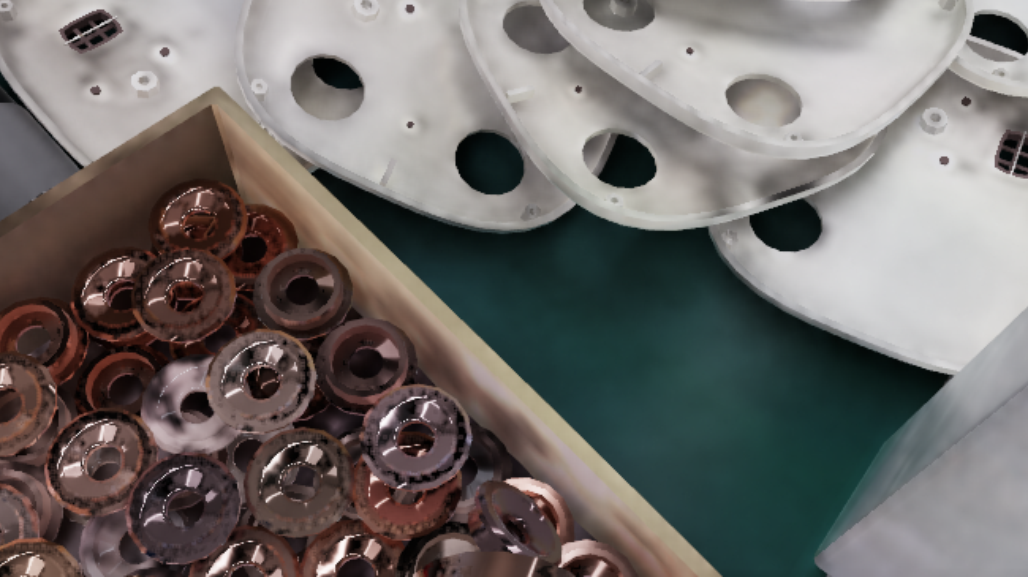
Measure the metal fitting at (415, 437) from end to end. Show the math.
True size ≈ 2.1 cm
Edge pixels: (360, 447), (471, 428)
Size in the image = √((471 - 360)² + (447 - 428)²) = 113 px
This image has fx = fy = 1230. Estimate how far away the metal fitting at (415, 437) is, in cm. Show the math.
Distance from the camera = focal length × true size / size in the image = 1230 × 2.1 / 113 = 22.9 cm
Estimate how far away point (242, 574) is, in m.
0.248
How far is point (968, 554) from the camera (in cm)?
24.0
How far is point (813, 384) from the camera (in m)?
0.322
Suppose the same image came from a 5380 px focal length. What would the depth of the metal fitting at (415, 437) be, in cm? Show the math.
Distance from the camera = focal length × true size / size in the image = 5380 × 2.1 / 113 = 100.0 cm
